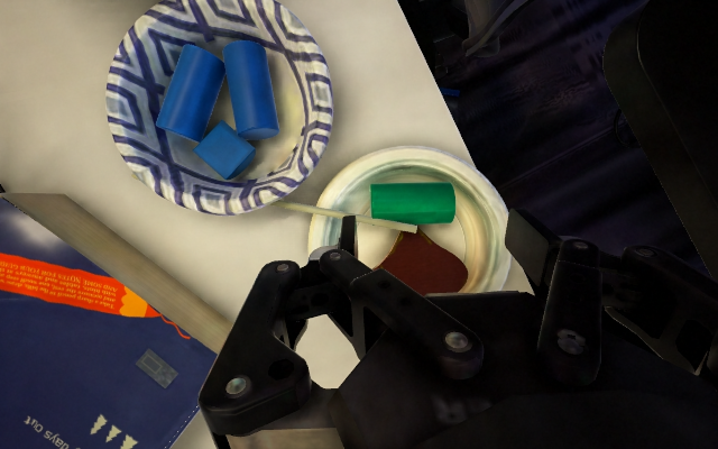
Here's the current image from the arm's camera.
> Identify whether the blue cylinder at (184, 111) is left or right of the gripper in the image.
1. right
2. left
2.
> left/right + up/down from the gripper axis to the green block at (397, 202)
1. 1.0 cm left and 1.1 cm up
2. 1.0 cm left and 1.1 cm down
2.
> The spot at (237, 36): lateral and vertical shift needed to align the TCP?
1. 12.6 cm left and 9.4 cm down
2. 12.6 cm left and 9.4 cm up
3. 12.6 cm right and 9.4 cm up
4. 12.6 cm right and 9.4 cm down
2.
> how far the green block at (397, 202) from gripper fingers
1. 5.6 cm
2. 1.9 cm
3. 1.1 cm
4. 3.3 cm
1.
